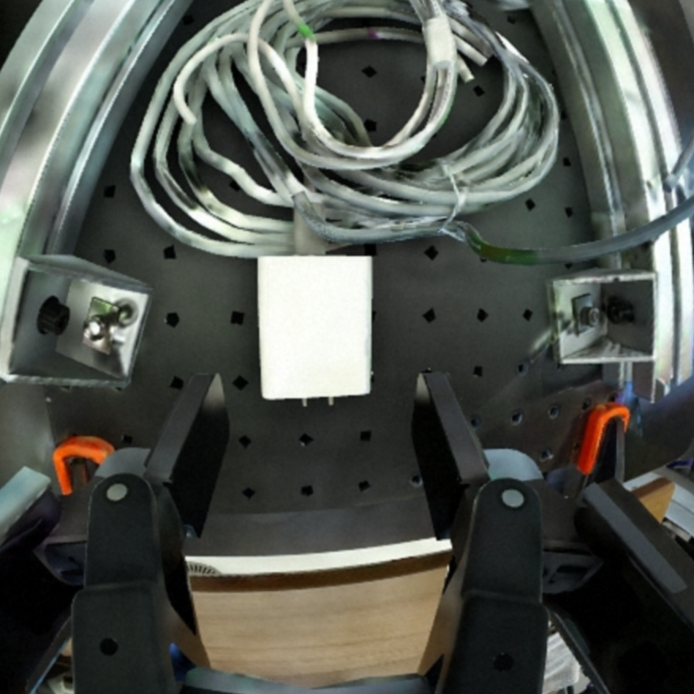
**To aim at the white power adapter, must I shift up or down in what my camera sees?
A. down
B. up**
B

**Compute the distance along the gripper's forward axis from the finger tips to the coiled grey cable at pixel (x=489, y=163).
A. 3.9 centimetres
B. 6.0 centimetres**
B

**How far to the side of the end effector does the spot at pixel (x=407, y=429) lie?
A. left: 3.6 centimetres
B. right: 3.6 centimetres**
B

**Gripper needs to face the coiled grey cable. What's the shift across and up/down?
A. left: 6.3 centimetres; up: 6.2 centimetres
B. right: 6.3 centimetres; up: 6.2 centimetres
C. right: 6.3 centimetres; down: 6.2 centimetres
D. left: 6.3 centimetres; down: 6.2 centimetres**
B

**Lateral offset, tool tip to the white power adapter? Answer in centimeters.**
left: 0.6 centimetres

